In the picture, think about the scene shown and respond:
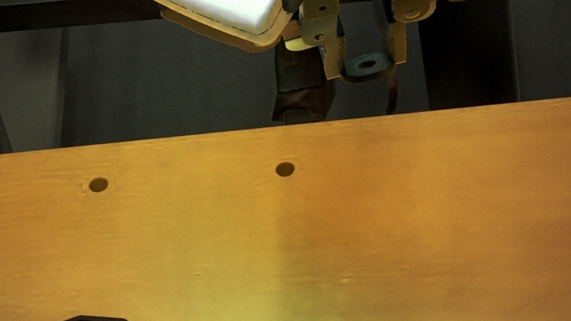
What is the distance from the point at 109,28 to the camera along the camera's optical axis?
2.303 m

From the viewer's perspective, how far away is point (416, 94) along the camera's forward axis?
7.162 feet

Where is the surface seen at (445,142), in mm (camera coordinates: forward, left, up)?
(971, -68, 8)

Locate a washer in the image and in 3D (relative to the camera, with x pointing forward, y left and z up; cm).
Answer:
(379, 70), at (81.1, -3.3, 3.2)

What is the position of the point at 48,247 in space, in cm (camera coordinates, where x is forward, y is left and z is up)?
(96.2, 9.9, -3.7)

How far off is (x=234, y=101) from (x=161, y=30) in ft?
0.429

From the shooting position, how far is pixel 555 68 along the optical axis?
218.0 centimetres

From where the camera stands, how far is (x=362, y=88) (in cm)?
219.7

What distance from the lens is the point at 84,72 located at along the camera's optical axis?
226.5cm

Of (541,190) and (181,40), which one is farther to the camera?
(181,40)

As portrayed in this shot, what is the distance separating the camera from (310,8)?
2.462 feet

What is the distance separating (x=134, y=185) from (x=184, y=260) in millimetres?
49

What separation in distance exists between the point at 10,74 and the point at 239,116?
0.737 ft

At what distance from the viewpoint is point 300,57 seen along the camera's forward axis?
3.588 ft

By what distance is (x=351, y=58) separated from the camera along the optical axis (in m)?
2.227

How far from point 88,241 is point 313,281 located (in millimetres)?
100

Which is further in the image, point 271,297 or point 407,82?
point 407,82

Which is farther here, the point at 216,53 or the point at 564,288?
the point at 216,53
